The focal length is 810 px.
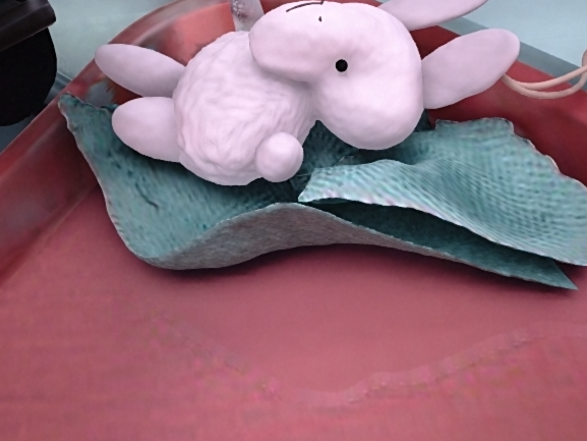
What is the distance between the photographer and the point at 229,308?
206 mm

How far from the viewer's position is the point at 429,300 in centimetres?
20.2

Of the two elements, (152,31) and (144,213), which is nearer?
(144,213)

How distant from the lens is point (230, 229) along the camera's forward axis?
0.185 m

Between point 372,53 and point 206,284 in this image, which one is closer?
point 372,53

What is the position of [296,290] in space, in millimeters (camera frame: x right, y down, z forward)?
(1, 18, 207)

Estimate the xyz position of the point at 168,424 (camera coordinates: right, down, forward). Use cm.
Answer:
(-3.0, 4.8, 19.2)

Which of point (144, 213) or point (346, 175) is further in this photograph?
point (144, 213)

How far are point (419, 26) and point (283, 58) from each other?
0.039m

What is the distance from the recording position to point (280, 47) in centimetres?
18.4

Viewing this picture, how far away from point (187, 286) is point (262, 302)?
20 millimetres

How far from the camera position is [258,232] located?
7.44 inches

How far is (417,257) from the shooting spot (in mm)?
209

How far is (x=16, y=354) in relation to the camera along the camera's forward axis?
20.5 cm

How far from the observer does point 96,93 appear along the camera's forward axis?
0.746 feet

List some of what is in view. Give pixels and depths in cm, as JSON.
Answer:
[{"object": "pink bunny", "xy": [270, 110], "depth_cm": 19.3}]

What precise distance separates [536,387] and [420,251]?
0.137 ft

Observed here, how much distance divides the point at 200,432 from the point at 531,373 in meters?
0.079
